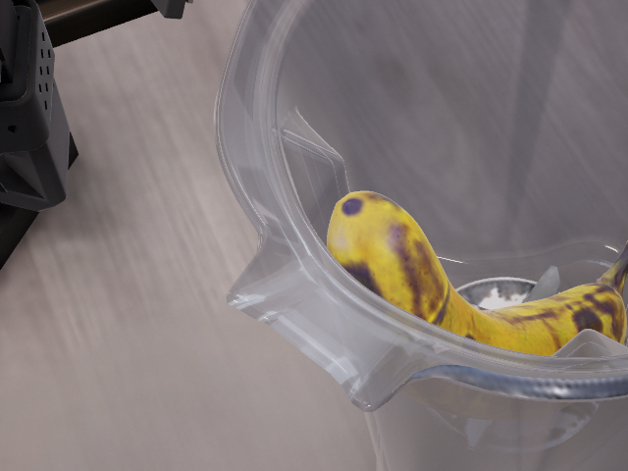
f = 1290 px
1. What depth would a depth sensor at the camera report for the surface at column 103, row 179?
Roughly 57.6 cm.
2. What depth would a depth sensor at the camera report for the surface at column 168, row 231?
Roughly 56.0 cm.
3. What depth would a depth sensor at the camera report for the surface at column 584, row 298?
Roughly 45.8 cm.
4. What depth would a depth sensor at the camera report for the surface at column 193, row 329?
Roughly 53.4 cm.
